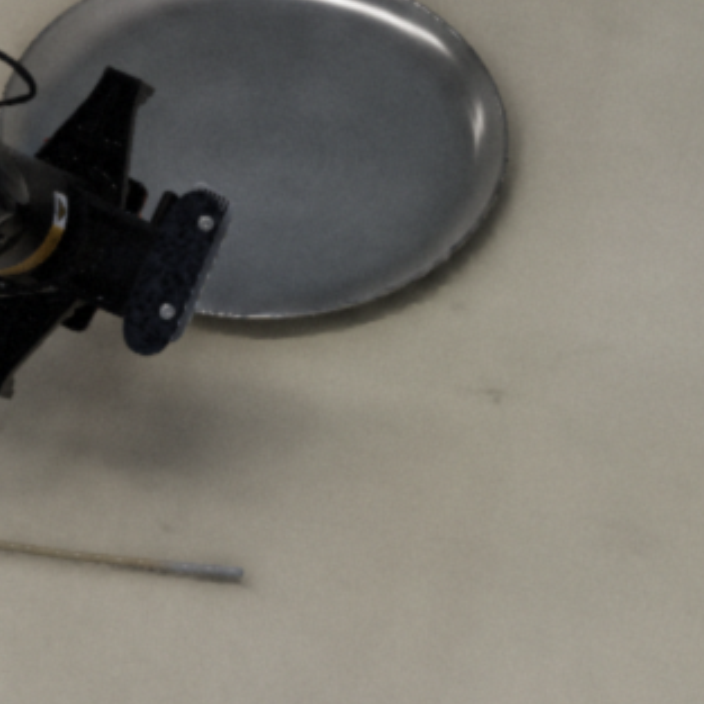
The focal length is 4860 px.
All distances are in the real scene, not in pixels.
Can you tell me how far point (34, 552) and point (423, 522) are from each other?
18.7 cm

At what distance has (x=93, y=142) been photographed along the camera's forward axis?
7.536 ft

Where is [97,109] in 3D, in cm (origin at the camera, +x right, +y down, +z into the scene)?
(-12.1, -11.5, 230.4)

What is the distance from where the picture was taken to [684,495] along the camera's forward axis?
2.34 m

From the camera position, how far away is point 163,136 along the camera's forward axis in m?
2.49

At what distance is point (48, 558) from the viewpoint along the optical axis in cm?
230.1

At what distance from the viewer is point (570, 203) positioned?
247.4cm

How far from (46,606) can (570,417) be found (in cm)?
28.1

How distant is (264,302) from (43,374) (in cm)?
11.9

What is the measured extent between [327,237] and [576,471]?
0.19 metres

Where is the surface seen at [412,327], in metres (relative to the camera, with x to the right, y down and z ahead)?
(0.030, -0.012, 2.412)

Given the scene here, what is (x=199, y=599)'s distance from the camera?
228.8 centimetres

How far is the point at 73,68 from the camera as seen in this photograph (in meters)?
2.52

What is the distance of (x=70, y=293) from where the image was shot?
88.13 inches

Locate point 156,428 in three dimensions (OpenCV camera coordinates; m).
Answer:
(-0.095, 0.037, 2.360)

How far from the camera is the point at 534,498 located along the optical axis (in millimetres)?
2339

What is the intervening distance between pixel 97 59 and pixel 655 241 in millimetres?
310

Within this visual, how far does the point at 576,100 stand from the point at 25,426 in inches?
14.29
